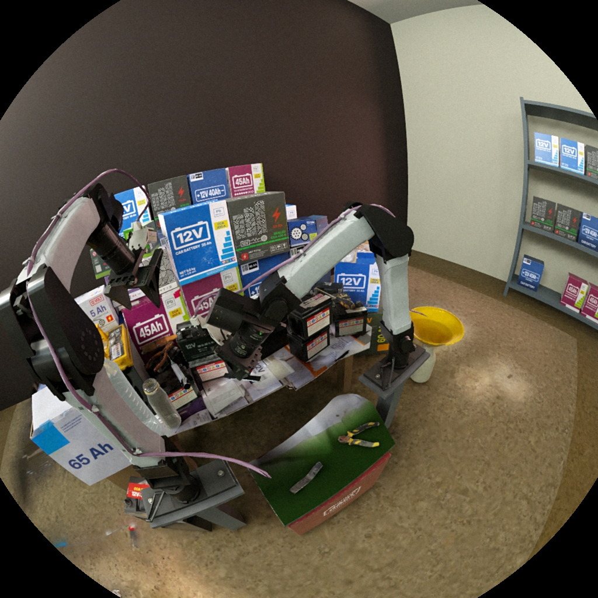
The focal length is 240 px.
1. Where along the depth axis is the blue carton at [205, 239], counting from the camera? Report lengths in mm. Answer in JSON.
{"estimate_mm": 683}
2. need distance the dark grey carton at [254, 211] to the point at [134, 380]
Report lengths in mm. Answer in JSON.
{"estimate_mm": 609}
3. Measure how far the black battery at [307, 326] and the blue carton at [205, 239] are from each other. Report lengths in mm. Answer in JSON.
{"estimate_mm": 402}
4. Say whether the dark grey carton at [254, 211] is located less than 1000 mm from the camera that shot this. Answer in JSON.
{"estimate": true}
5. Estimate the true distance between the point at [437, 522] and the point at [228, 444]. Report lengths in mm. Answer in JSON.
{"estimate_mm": 809}
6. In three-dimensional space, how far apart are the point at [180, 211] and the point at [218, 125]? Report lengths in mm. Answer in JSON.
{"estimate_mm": 932}
